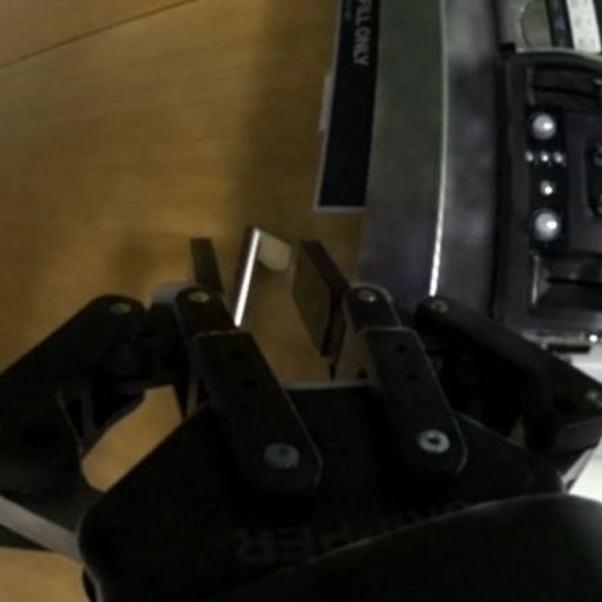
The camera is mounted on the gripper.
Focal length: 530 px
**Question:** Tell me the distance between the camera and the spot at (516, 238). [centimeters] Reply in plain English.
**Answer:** The depth at the spot at (516, 238) is 42.2 cm.

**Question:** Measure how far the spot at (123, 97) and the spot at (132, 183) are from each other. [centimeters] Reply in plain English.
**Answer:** The spot at (132, 183) lies at a distance from the spot at (123, 97) of about 8.6 cm.

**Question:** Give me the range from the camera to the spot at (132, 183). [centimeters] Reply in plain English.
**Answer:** Measured from the camera, the spot at (132, 183) is 34.9 cm away.

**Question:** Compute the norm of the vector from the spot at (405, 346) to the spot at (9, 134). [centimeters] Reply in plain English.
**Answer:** distance from the spot at (405, 346) to the spot at (9, 134) is roughly 49.3 cm

